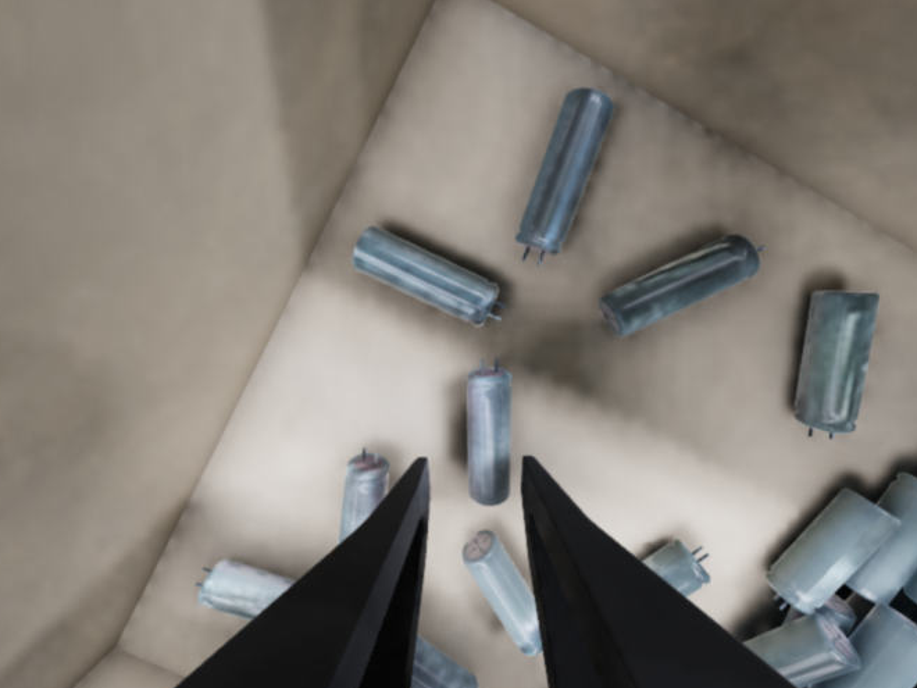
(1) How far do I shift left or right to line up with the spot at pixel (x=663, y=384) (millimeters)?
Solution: right by 61
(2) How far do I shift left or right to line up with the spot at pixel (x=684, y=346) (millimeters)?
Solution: right by 66
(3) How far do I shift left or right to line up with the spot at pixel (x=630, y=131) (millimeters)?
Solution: right by 44
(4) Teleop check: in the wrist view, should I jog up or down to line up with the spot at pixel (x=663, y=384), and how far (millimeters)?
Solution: up by 18
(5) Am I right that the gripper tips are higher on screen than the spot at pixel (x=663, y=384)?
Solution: no
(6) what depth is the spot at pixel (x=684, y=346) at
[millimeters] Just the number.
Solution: 112
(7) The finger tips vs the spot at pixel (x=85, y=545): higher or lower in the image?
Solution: higher
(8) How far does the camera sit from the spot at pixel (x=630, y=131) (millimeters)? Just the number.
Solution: 102
